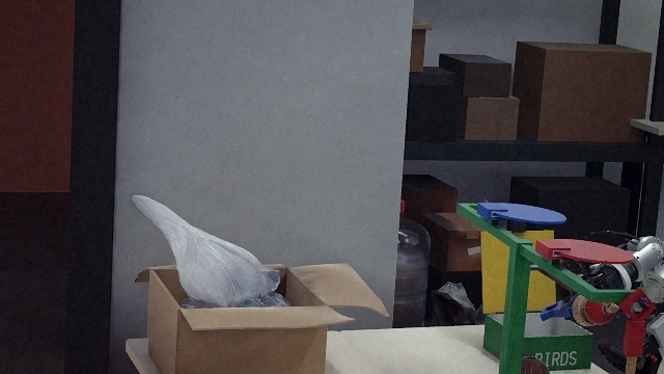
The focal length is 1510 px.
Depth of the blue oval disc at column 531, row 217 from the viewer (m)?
Roughly 2.38 m from the viewpoint.

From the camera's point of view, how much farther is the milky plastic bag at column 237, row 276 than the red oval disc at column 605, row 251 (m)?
It's 0.38 m farther away.

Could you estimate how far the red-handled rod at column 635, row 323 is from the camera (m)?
Roughly 2.03 m from the viewpoint.

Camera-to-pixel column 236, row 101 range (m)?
I'd estimate 2.74 m.

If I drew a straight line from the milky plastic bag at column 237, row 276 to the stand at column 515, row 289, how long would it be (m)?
Roughly 0.51 m.

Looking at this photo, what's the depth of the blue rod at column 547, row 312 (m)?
It's 2.47 m away.

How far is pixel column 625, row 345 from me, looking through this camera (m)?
2.04 m or so.

